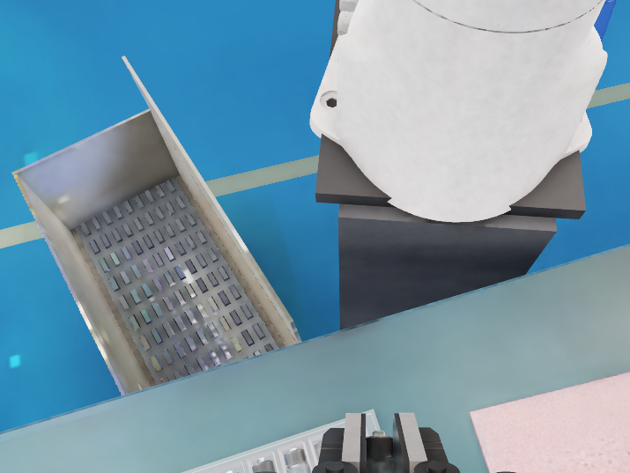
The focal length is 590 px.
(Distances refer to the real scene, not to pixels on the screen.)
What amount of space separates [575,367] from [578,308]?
0.037 meters

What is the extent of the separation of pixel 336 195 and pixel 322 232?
841mm

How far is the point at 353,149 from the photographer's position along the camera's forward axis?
0.375 m

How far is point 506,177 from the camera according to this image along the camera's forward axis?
341 millimetres

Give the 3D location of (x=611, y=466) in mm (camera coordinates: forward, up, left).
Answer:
(299, -123, -158)

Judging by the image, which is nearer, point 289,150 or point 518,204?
point 518,204

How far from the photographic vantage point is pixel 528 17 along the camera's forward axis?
0.788 feet

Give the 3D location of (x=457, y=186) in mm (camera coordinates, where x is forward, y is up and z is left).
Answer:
(342, 29, -84)

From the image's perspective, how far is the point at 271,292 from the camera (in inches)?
21.94

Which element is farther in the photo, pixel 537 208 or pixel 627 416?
pixel 537 208

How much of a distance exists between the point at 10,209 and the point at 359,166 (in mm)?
1104

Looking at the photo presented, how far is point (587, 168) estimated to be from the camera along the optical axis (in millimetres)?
1256

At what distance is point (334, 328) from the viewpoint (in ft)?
3.675

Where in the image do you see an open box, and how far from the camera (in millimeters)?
(93, 173), 809 millimeters

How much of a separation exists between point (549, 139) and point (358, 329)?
15.7 cm

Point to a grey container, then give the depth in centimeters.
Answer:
(189,305), 80.4 centimeters

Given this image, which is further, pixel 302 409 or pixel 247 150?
pixel 247 150

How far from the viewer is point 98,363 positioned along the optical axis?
1111 mm

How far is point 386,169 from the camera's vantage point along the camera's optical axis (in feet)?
1.176
